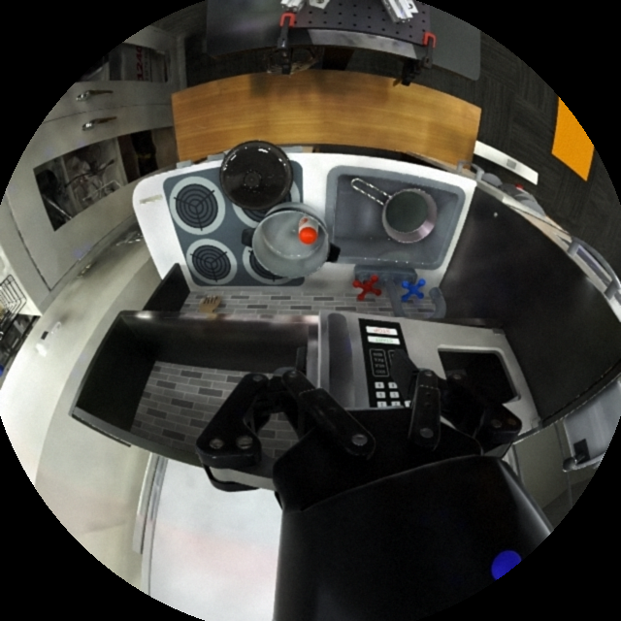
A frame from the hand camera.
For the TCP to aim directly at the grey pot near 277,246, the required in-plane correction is 9cm left and 9cm up.
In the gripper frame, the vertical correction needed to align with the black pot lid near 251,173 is 20cm up.
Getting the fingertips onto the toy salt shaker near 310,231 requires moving 3cm left, 11cm up and 19cm forward.
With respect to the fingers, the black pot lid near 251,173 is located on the left.
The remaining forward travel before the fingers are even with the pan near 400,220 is 31cm.
